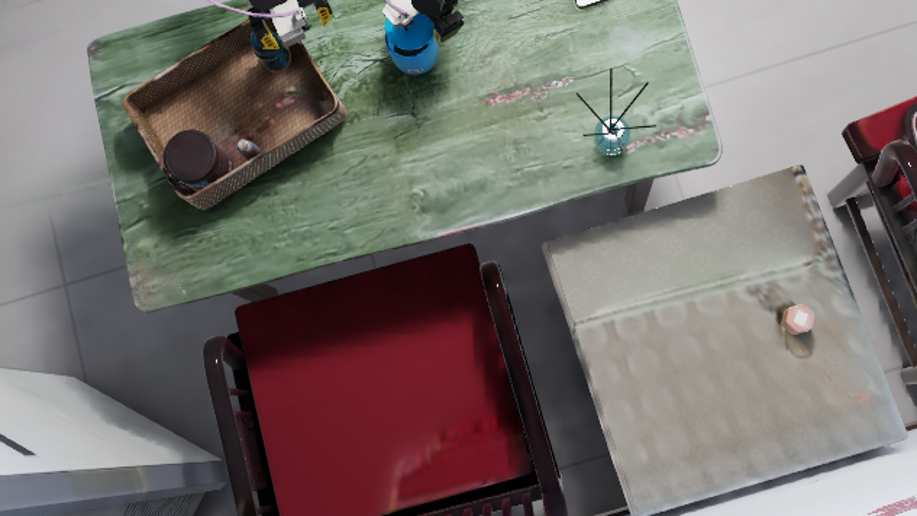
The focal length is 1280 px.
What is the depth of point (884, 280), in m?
2.997
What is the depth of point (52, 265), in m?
3.375
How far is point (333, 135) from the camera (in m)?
2.586
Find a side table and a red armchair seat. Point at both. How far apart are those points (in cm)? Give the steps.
Side table: at (712, 312), depth: about 256.1 cm
Red armchair seat: at (402, 419), depth: about 270.3 cm
Difference in the image plane: about 67.1 cm
Depth difference = 270.3 - 256.1 = 14.2 cm
Distance = sqrt(difference in the image plane^2 + depth difference^2) = sqrt(67.1^2 + 14.2^2) = 68.6 cm
